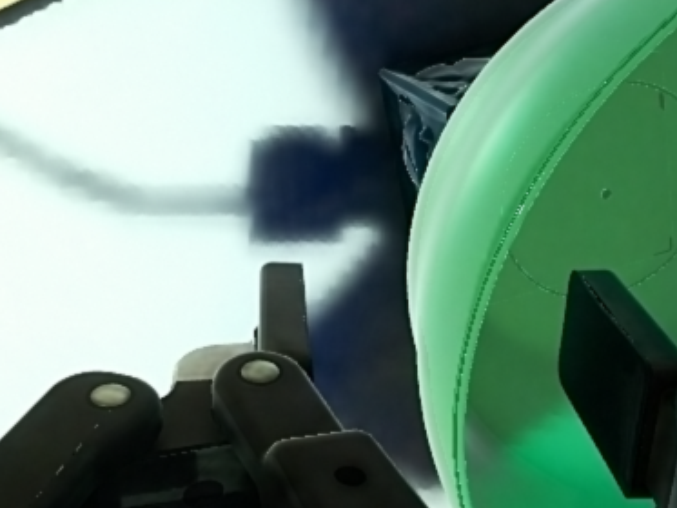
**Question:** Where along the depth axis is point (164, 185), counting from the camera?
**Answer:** 27.4 centimetres.

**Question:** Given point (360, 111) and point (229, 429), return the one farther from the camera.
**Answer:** Point (360, 111).

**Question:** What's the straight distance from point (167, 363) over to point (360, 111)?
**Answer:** 9.6 centimetres.

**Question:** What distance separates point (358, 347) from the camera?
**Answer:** 30.9 centimetres.

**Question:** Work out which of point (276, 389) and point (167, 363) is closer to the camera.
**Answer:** Point (276, 389).

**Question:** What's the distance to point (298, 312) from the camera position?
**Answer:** 14.4 centimetres.

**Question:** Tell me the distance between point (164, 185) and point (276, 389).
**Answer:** 16.5 centimetres.

